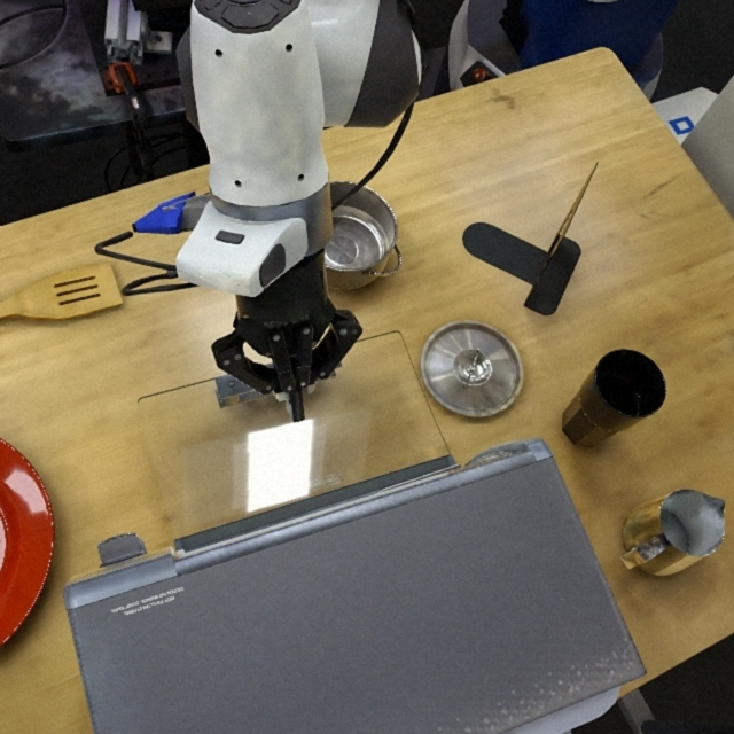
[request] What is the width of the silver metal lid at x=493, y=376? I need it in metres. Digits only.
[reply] 0.121
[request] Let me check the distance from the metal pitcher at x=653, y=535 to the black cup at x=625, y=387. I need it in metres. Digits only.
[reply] 0.158
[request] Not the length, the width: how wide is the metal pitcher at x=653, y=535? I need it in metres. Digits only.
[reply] 0.105
